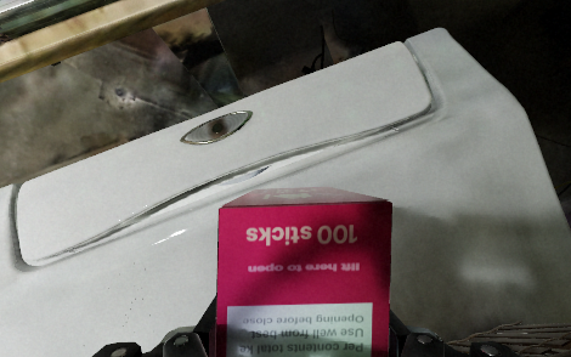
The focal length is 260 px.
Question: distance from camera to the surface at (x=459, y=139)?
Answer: 28.9 cm.

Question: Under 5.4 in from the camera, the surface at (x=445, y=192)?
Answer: No

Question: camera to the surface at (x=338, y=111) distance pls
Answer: It's 32.3 cm away.

